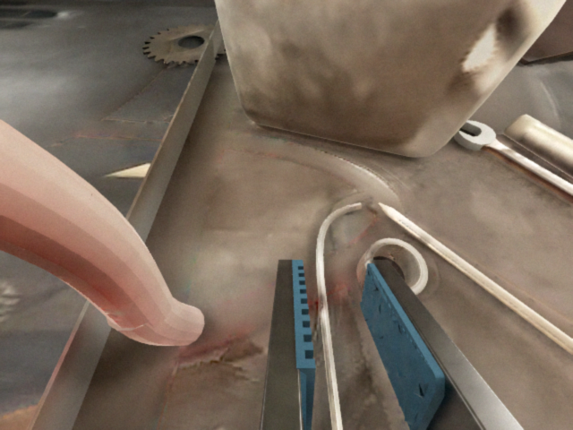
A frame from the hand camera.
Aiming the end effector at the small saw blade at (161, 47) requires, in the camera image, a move up.
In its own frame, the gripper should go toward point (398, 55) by 40 mm to the right and 92 mm up.
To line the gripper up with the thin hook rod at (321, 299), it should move 1 mm to the left and 19 mm down.
